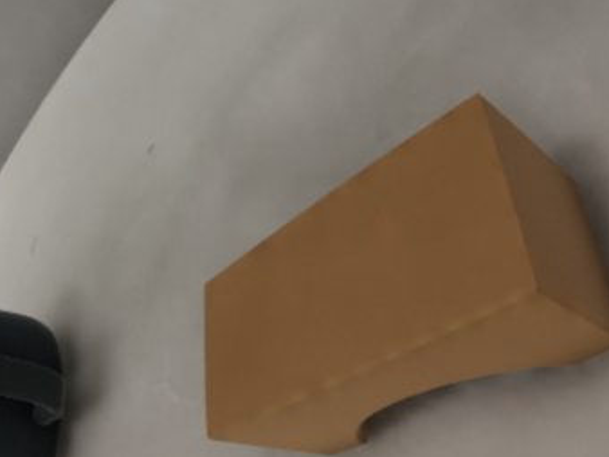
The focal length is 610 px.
Comparing the point at (590, 328) and the point at (139, 436), the smaller distance from the camera belongs to the point at (590, 328).
Comparing the point at (499, 38) and the point at (600, 63), the smaller distance from the camera belongs to the point at (600, 63).
Comparing the point at (116, 385) and the light brown block @ (418, 234), the smaller distance from the camera belongs to the light brown block @ (418, 234).
Comparing the point at (98, 297) and the point at (191, 0), the smaller distance from the camera belongs to the point at (98, 297).
